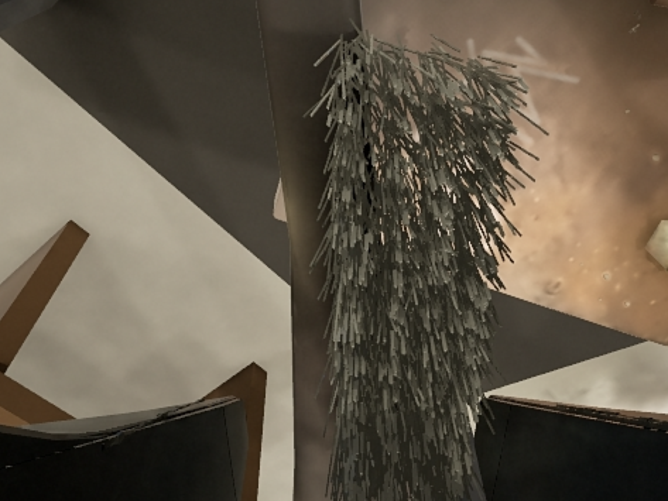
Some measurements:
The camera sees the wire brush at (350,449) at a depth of 96 mm.
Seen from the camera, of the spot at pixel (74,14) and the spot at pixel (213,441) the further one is the spot at pixel (74,14).
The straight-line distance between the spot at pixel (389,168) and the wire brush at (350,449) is 48 mm.
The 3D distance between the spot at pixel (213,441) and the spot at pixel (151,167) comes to 686 mm.
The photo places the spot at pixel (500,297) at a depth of 857 mm.
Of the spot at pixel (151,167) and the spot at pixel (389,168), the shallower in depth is the spot at pixel (389,168).
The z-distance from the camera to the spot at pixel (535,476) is 79 mm.
